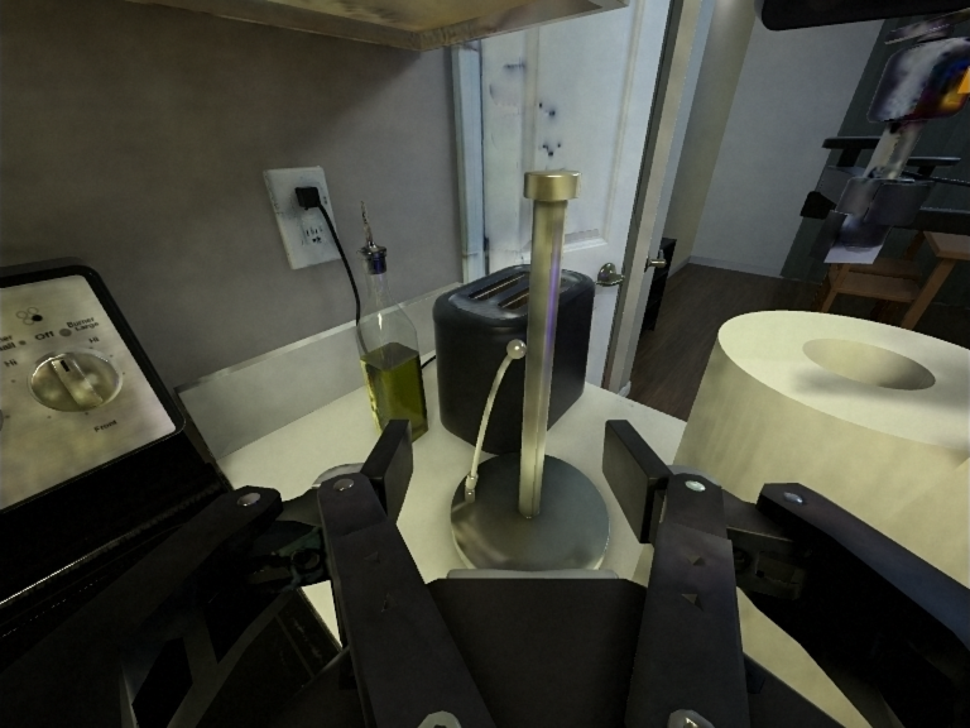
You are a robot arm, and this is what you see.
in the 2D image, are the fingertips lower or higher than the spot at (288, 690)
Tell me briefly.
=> The fingertips are higher in the 2D image.
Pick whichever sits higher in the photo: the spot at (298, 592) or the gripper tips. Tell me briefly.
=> The gripper tips are higher in the photo.
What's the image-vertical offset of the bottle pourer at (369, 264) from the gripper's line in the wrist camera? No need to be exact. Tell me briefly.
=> Nudge it 6 cm up.
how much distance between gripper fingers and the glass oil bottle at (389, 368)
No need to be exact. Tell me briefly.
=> 31 cm.
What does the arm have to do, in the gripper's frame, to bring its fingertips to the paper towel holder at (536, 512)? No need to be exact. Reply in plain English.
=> 5 cm to the right, 19 cm down and 21 cm forward, gripper frame.
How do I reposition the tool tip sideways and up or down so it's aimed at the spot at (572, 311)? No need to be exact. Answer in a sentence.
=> Move 10 cm to the right and 1 cm up to align with the spot at (572, 311).
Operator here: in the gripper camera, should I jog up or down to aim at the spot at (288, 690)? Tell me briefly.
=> Should be down.
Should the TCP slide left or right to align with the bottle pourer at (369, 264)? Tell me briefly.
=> Hmm, left.
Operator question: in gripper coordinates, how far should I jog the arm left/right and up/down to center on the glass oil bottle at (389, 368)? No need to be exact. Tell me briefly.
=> It's 12 cm to the left and 5 cm down.
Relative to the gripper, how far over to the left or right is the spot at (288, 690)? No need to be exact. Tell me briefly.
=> From here, 16 cm to the left.
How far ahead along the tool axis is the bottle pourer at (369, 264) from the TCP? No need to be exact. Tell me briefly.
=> 27 cm more.
